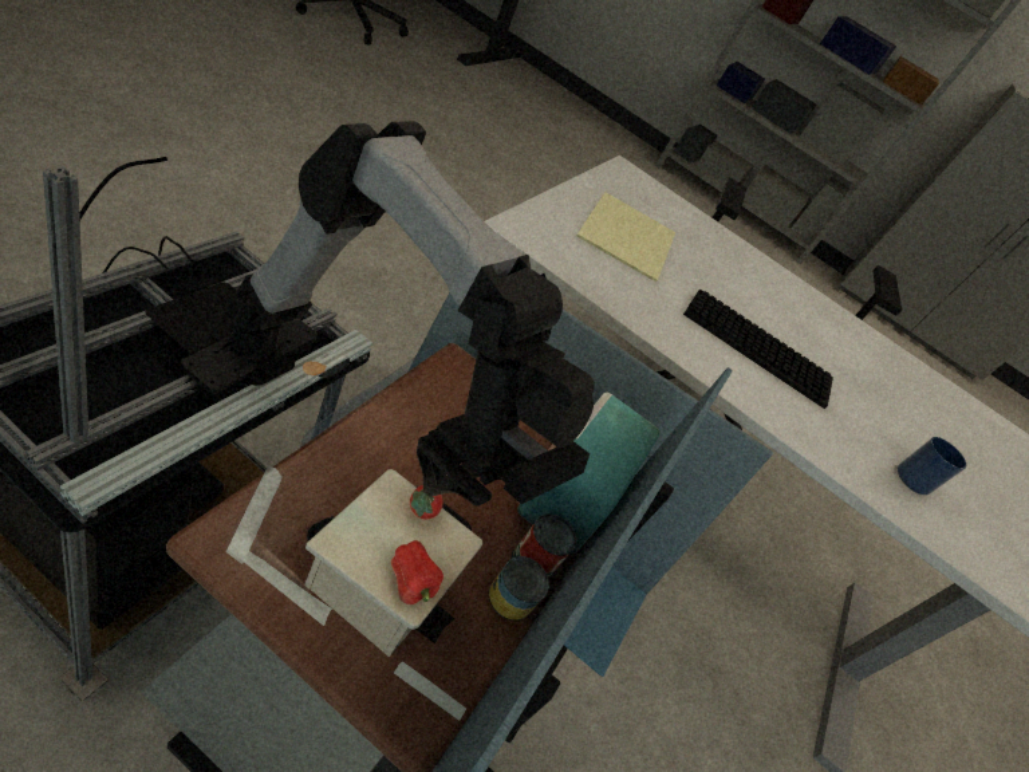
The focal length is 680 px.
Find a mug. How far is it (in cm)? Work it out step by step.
Position in the image: (919, 473)
Opposite edges: (905, 485), (956, 447)
Span in pixels = sqrt((956 - 905)^2 + (485 - 447)^2) = 64 px
True span: about 12.3 cm
Depth = focal length * true span / span in pixels = 680 * 12.3 / 64 = 130.7 cm
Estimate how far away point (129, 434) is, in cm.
89.2
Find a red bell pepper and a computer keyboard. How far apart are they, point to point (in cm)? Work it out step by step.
Red bell pepper: at (412, 564), depth: about 72.5 cm
Computer keyboard: at (744, 335), depth: about 149.0 cm
Gap in the image plane: about 68.3 cm
Depth gap = 149.0 - 72.5 = 76.5 cm
Total distance = sqrt(gap in the image plane^2 + depth gap^2) = sqrt(68.3^2 + 76.5^2) = 102.6 cm
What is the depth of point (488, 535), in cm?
96.4
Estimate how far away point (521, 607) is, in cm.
86.4
